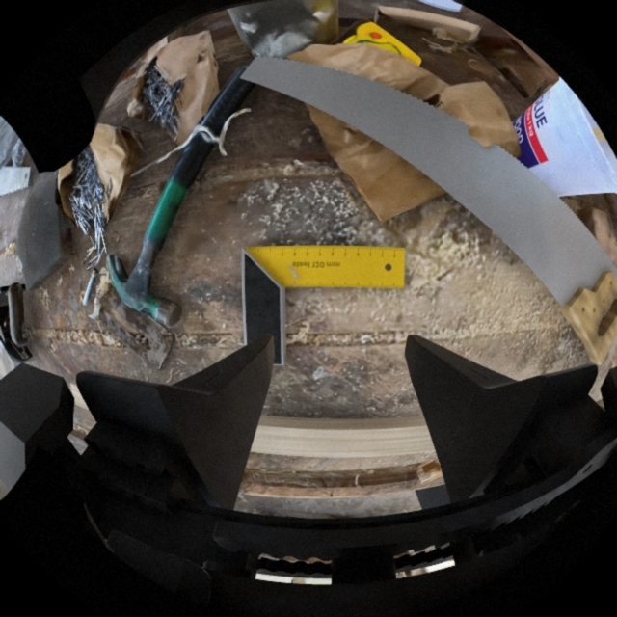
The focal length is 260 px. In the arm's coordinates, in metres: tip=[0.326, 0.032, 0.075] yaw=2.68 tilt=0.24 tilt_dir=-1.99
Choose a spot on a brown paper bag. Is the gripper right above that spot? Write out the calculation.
Brown paper bag: pixel (109, 179)
Where the gripper would land: (333, 311)
Gap right in the picture ≈ -0.213 m
Gap up in the picture ≈ 0.135 m
Picture right, in the arm's axes = (cos(yaw), sin(yaw)) = (cos(2.68), sin(2.68)) = (-0.895, 0.445)
Picture up, in the arm's axes = (-sin(yaw), cos(yaw)) = (-0.445, -0.895)
Move = gap right × picture right + gap up × picture up = -0.213 × (-0.895, 0.445) + 0.135 × (-0.445, -0.895) = (0.131, -0.216) m
Target = tip + move = (0.326, 0.032) + (0.131, -0.216) = (0.457, -0.184) m
Distance to move = √(0.131² + (-0.216)²) = 0.253 m
Lined up (within 0.02 m)? 0.253 ≥ 0.02, so no
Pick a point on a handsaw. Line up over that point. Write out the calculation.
Handsaw: pixel (534, 238)
Where the gripper would land: (333, 311)
Gap right in the picture ≈ 0.184 m
Gap up in the picture ≈ 0.070 m
Picture right, in the arm's axes = (cos(yaw), sin(yaw)) = (cos(2.68), sin(2.68)) = (-0.895, 0.445)
Picture up, in the arm's axes = (-sin(yaw), cos(yaw)) = (-0.445, -0.895)
Move = gap right × picture right + gap up × picture up = 0.184 × (-0.895, 0.445) + 0.070 × (-0.445, -0.895) = (-0.196, 0.019) m
Target = tip + move = (0.326, 0.032) + (-0.196, 0.019) = (0.130, 0.051) m
Distance to move = √((-0.196)² + 0.019²) = 0.197 m
Lined up before moving (within 0.02 m)? 0.197 ≥ 0.02, so no
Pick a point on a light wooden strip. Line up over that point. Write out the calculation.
Light wooden strip: pixel (404, 441)
Where the gripper would land: (333, 311)
Gap right in the picture ≈ 0.070 m
Gap up in the picture ≈ -0.120 m
Picture right, in the arm's axes = (cos(yaw), sin(yaw)) = (cos(2.68), sin(2.68)) = (-0.895, 0.445)
Picture up, in the arm's axes = (-sin(yaw), cos(yaw)) = (-0.445, -0.895)
Move = gap right × picture right + gap up × picture up = 0.070 × (-0.895, 0.445) + (-0.120) × (-0.445, -0.895) = (-0.009, 0.139) m
Target = tip + move = (0.326, 0.032) + (-0.009, 0.139) = (0.317, 0.171) m
Distance to move = √((-0.009)² + 0.139²) = 0.139 m
Lined up before moving (within 0.02 m)? 0.139 ≥ 0.02, so no
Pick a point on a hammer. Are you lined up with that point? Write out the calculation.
Hammer: pixel (160, 228)
Where the gripper would land: (333, 311)
Gap right in the picture ≈ -0.150 m
Gap up in the picture ≈ 0.077 m
Picture right, in the arm's axes = (cos(yaw), sin(yaw)) = (cos(2.68), sin(2.68)) = (-0.895, 0.445)
Picture up, in the arm's axes = (-sin(yaw), cos(yaw)) = (-0.445, -0.895)
Move = gap right × picture right + gap up × picture up = -0.150 × (-0.895, 0.445) + 0.077 × (-0.445, -0.895) = (0.100, -0.136) m
Target = tip + move = (0.326, 0.032) + (0.100, -0.136) = (0.426, -0.104) m
Distance to move = √(0.100² + (-0.136)²) = 0.169 m
Lined up (within 0.02 m)? 0.169 ≥ 0.02, so no
